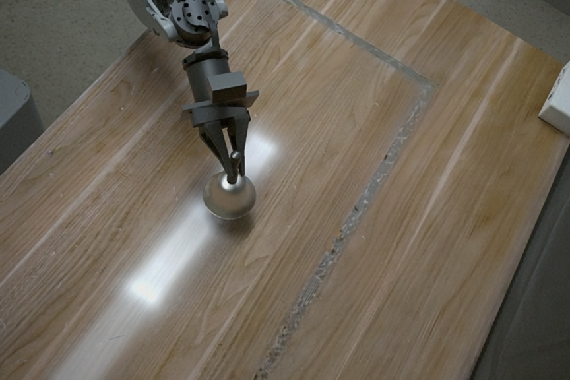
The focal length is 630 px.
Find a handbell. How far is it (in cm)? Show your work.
Position in the image: (228, 198)
Edges: (215, 174), (253, 206)
Span in pixels = √((253 − 215)² + (206 − 174)²) = 50 px
Real span ≈ 7.4 cm
Depth = focal length × real span / span in pixels = 630 × 7.4 / 50 = 93.2 cm
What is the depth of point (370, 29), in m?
1.180
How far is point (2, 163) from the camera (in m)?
1.704
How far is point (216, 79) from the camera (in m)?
0.752
